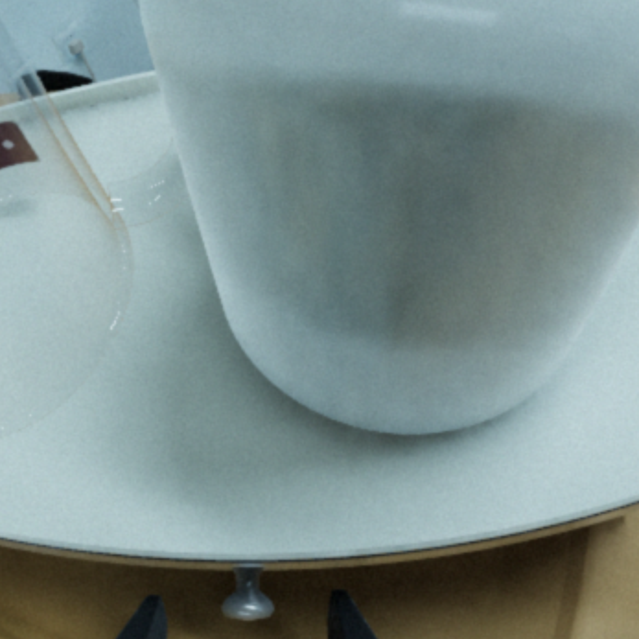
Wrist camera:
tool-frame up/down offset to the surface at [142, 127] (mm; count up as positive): +103
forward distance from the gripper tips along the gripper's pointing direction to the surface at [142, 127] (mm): 82
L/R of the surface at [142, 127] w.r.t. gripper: left
